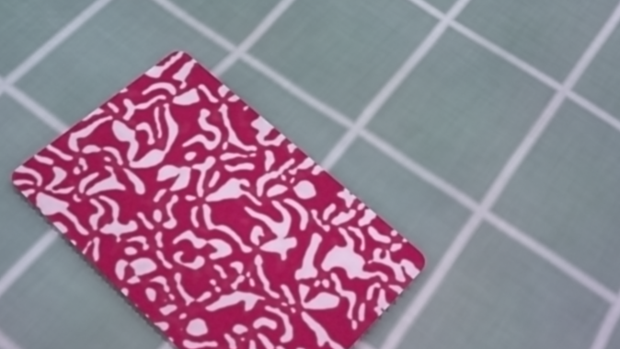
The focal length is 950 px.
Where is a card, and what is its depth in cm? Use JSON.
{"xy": [185, 145], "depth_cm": 23.5}
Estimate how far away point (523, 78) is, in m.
0.262
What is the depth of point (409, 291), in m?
0.222
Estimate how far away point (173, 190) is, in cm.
22.7
